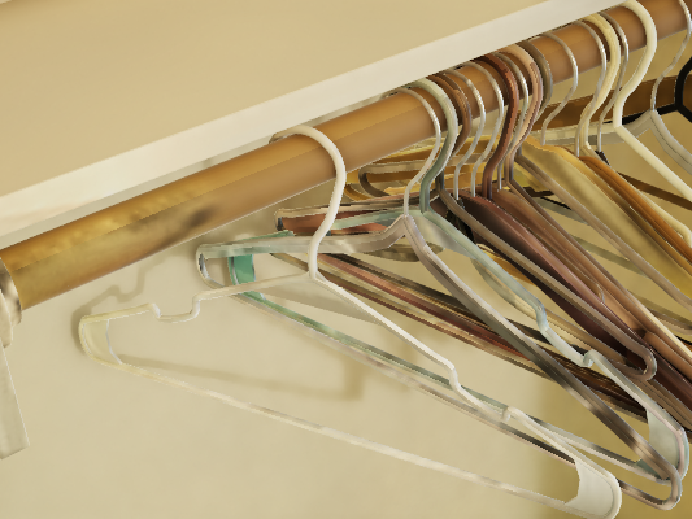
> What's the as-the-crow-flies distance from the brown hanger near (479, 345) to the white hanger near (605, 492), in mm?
163 mm
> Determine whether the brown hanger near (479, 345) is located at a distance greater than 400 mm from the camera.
yes
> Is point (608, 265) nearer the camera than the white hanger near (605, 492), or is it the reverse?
the white hanger near (605, 492)
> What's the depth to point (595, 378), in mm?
868 mm
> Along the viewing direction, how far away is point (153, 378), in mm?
926 mm
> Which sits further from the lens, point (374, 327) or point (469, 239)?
point (374, 327)
